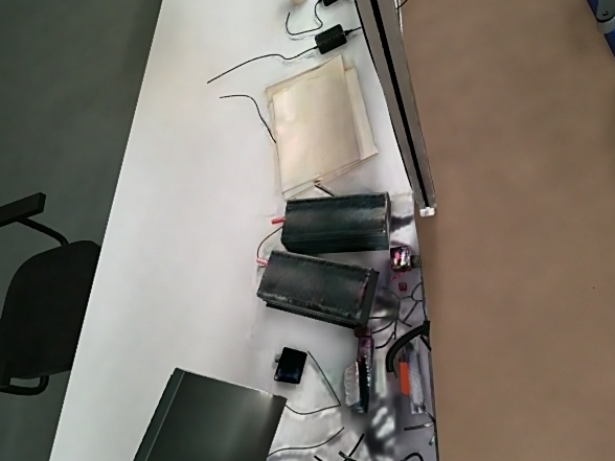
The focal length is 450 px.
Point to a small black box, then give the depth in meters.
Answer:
[292,363], 0.948 meters

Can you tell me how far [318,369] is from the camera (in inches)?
37.00

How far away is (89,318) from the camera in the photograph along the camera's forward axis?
4.008 feet

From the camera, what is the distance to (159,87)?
1.54m

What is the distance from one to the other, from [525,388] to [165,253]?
905mm

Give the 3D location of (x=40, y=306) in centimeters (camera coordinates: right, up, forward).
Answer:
(-97.4, -27.8, 163.8)

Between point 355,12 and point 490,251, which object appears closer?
point 490,251

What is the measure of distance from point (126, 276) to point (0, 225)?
0.70m

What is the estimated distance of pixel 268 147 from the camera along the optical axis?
124.8 centimetres

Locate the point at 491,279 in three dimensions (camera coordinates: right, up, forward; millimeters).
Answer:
(361, -97, 885)

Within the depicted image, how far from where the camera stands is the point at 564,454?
28.81 inches

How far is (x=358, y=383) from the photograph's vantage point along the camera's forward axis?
0.88 m

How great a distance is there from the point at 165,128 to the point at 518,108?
1023 mm

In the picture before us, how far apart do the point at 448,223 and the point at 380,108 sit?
0.38 m

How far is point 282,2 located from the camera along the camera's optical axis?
1494mm

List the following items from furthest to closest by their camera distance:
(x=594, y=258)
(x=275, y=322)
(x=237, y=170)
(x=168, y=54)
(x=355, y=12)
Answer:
(x=168, y=54) → (x=355, y=12) → (x=237, y=170) → (x=275, y=322) → (x=594, y=258)

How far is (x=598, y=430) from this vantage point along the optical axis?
729 millimetres

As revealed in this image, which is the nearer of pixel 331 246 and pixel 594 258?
pixel 594 258
